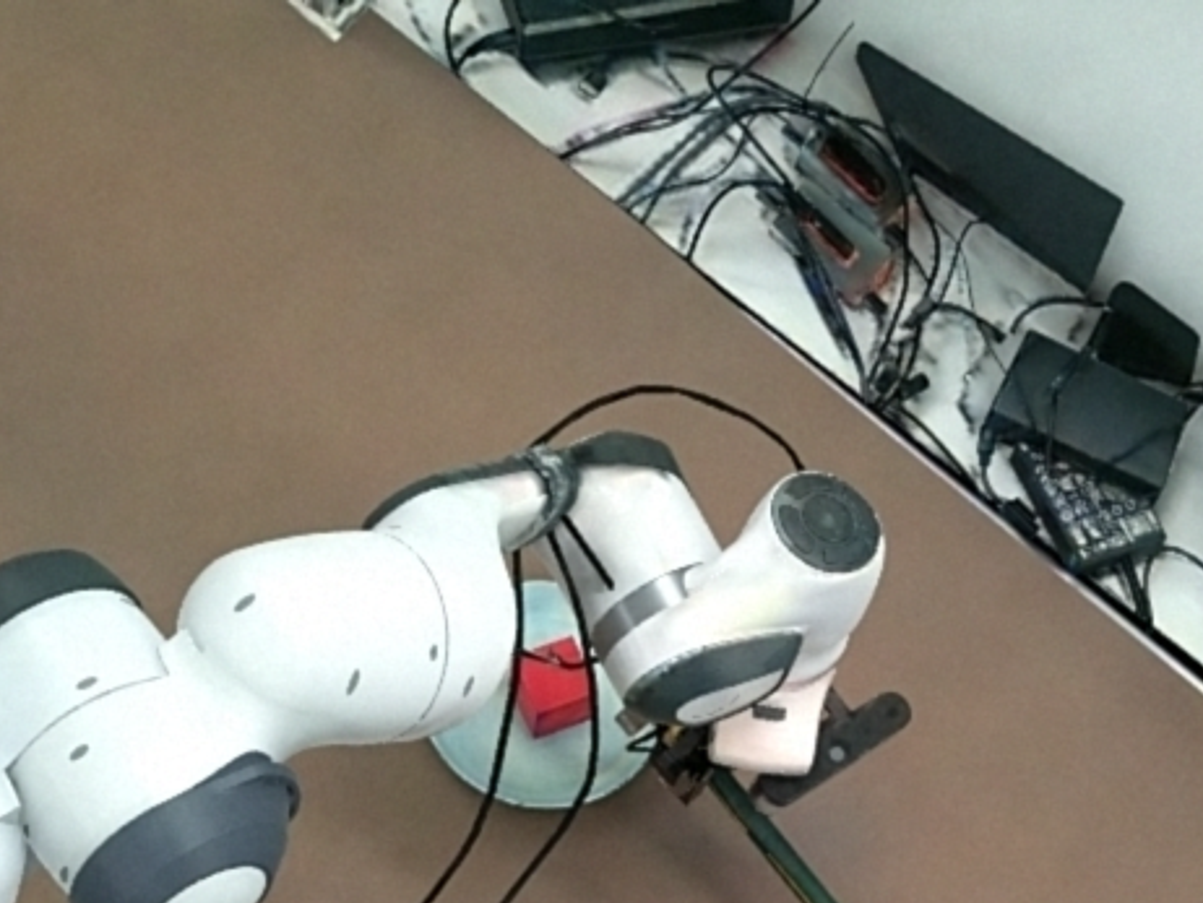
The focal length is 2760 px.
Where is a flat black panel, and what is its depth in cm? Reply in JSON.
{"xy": [990, 196], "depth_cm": 228.8}
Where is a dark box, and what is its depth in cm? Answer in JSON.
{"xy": [1089, 519], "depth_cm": 217.1}
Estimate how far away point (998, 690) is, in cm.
211.8
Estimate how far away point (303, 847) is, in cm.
198.6
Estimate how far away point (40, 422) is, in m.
2.090
